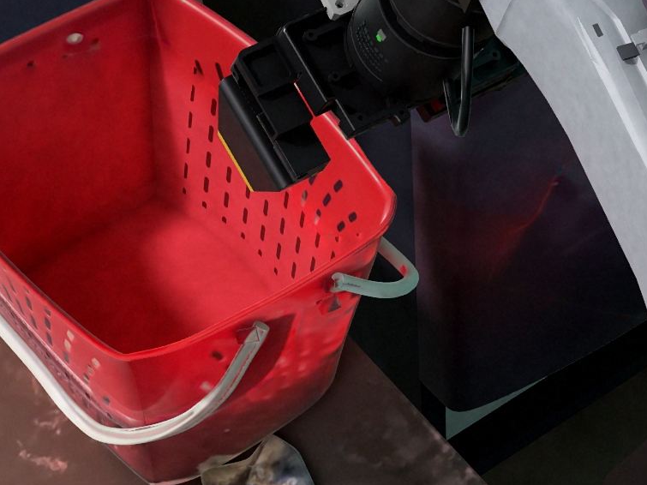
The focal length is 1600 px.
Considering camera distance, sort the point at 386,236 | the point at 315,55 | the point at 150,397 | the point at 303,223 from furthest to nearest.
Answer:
1. the point at 386,236
2. the point at 303,223
3. the point at 150,397
4. the point at 315,55

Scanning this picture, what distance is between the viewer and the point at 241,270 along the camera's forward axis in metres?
1.16

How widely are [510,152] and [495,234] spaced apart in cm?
9.4

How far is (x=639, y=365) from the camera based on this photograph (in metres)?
1.84

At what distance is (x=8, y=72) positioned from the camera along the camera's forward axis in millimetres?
1063

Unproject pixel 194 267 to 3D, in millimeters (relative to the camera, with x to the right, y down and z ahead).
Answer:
(-93, 18, 1157)

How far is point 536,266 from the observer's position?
1.42 m

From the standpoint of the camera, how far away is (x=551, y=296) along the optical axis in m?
1.47

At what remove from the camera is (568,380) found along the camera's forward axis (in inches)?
71.52

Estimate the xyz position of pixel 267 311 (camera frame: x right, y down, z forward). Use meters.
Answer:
(-0.032, 0.040, 0.924)

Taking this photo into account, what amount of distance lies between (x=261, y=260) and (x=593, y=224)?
397 mm

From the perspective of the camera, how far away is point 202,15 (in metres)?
1.08

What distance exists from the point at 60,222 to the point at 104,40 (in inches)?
5.65

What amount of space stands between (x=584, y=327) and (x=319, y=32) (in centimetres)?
85.8

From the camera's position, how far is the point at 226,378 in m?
0.92

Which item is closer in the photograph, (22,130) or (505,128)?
(22,130)

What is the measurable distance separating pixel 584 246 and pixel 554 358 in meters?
0.15

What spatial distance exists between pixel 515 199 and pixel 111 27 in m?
0.41

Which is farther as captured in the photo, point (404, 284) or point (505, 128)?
point (505, 128)

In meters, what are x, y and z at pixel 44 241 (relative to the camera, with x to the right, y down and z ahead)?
(-0.203, -0.001, 1.159)

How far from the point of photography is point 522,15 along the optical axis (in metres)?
0.58

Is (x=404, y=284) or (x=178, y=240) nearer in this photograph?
(x=404, y=284)

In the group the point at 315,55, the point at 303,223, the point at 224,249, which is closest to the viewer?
the point at 315,55
